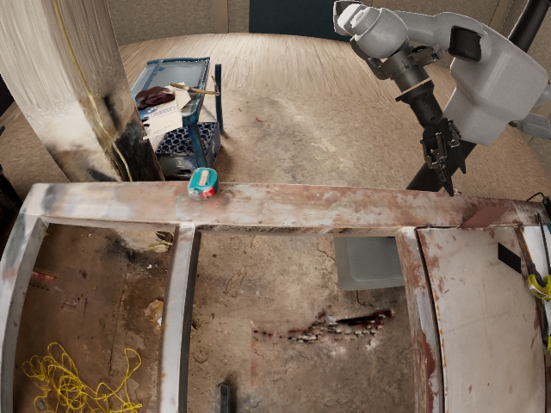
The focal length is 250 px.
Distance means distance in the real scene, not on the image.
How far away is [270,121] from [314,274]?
1.39m

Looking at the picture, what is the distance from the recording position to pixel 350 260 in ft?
3.92

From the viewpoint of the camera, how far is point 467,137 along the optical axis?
0.62 metres

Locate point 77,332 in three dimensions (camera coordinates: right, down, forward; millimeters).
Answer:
(-1212, 770, 1038)

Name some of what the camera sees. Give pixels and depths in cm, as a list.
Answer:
- yellow green bar clamp [534,281]: 37.6 cm
- grey metal sheet panel [485,308]: 37.5 cm
- dark red rag [161,95]: 103.7 cm
- flat black rectangular slab [509,259]: 43.7 cm
- torn cardboard sheet [165,115]: 101.2 cm
- teal tape measure [201,182]: 46.1 cm

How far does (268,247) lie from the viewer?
148.2 centimetres

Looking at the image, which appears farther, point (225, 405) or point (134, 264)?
point (134, 264)

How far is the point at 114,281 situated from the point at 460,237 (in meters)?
1.67

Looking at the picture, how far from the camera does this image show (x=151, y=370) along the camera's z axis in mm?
1016

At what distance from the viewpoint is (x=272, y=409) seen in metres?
0.97

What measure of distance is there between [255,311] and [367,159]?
147.3 centimetres

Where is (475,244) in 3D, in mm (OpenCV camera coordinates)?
(483, 93, 460)

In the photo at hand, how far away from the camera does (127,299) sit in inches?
47.77

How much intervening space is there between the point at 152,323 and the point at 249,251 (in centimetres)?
71.6

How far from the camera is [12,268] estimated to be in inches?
13.36

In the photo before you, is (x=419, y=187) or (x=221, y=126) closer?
(x=419, y=187)

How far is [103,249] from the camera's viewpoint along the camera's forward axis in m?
1.36

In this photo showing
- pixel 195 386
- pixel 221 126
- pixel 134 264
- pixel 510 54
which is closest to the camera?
pixel 510 54
